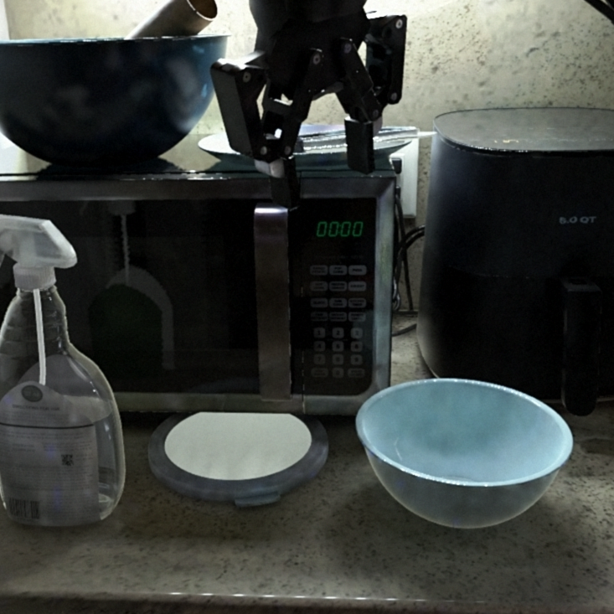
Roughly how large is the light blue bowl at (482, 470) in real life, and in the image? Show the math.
Real size: about 16.6 cm
Edge pixels: (366, 453), (571, 453)
Size in the image = 571 - 366 = 205 px
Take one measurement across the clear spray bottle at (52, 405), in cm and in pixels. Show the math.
Real size: about 21.4 cm
Edge pixels: (40, 289), (66, 525)
Size in the image = sqrt((66 - 40)^2 + (525 - 289)^2) = 237 px
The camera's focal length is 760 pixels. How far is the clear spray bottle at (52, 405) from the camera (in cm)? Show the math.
Depth = focal length * real size / size in the image = 760 * 21.4 / 237 = 68.6 cm
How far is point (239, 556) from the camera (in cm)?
63.3
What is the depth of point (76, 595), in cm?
59.8
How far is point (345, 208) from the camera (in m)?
0.721
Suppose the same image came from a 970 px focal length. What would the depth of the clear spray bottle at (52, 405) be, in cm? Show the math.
Depth = focal length * real size / size in the image = 970 * 21.4 / 237 = 87.6 cm
